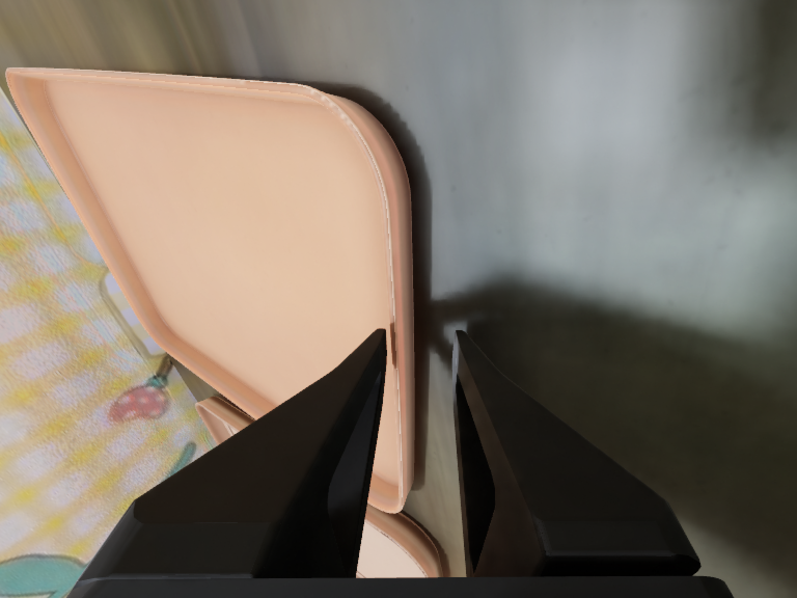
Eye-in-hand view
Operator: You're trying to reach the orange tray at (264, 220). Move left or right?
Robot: left
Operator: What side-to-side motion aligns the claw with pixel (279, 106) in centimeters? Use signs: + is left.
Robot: 4.7
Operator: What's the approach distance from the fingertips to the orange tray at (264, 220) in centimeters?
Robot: 5.8
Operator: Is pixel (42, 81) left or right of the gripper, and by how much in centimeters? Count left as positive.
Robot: 23.6
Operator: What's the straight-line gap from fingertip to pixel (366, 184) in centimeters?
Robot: 5.6
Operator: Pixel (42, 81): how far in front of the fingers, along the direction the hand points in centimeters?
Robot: 16.3
